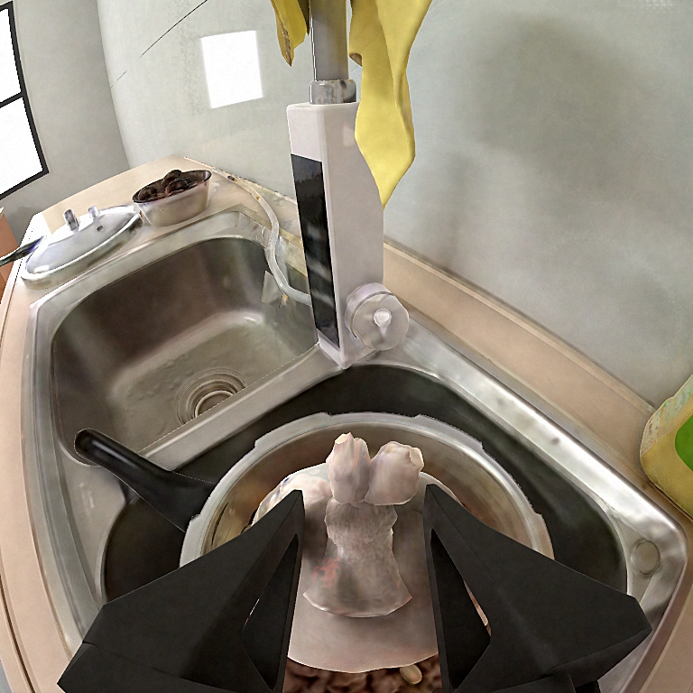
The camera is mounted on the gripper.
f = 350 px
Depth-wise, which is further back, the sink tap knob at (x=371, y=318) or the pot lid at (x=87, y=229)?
pot lid
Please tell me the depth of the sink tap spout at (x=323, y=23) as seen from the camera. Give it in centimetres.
14.0
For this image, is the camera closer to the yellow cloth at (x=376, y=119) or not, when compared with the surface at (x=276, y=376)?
Yes.
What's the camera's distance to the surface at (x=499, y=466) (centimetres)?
25.6
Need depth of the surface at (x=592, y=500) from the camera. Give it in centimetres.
21.4
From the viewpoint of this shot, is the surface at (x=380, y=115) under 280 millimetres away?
Yes.
